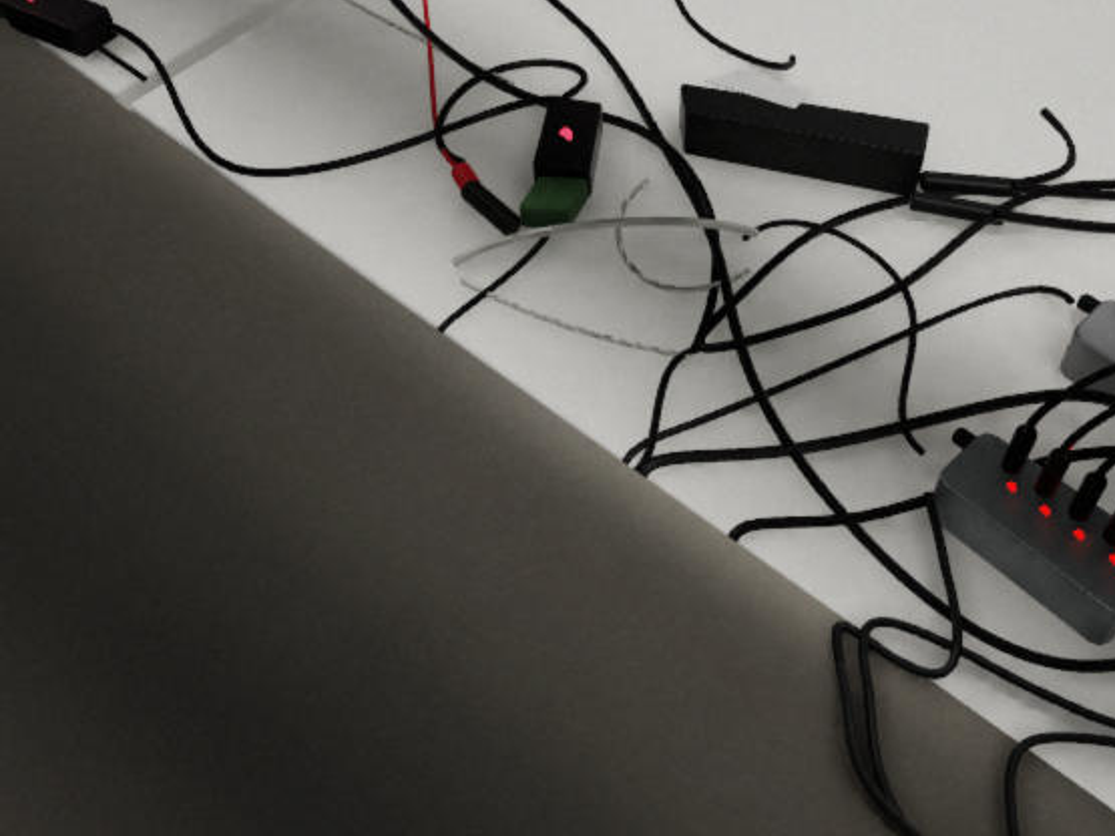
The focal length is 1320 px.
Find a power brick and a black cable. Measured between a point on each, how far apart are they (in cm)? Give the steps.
Power brick: at (762, 123), depth ≈ 66.1 cm
Black cable: at (1029, 686), depth ≈ 50.2 cm
Difference in the image plane ≈ 26.1 cm
Depth difference = 66.1 - 50.2 = 15.9 cm
Distance = √(difference in the image plane² + depth difference²) = √(26.1² + 15.9²) = 30.6 cm
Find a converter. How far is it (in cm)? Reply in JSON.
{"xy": [33, 13], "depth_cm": 73.1}
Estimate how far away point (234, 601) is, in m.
0.528
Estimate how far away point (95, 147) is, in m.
0.684
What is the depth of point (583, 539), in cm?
54.5
